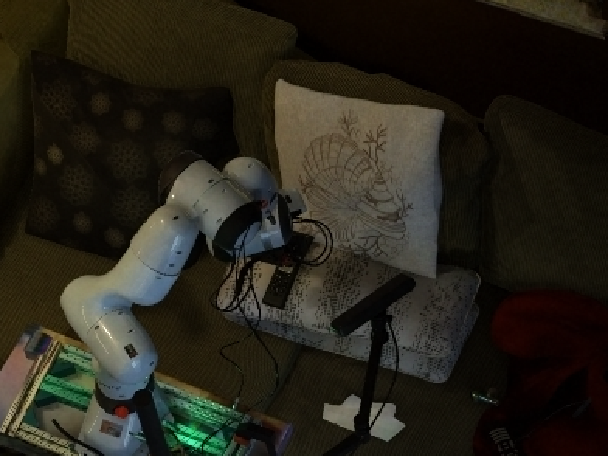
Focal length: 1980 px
How far does the black remote control @ (281,290) sit from the white cushion @ (338,165)?
a. 1.7 ft
b. 1.0 ft
b.
In the actual world, the spot at (352,323) is how far from the spot at (230,435)?
a. 1.4 ft
b. 0.9 ft
c. 0.6 ft
d. 2.1 ft
d.
Say whether the white cushion @ (338,165) sits closer to the lens than the spot at (352,323) does.
a. Yes
b. No
b.
Estimate how far from the lens the black remote control @ (281,290) is.
a. 25.3 ft
b. 14.8 ft
c. 8.7 ft
d. 5.1 ft
b.
Would you say the spot at (520,174) sits under 6 ft away from the camera?
a. Yes
b. No
b.
Find the depth of the spot at (419,340).
a. 9.0 ft
b. 14.6 ft
b.
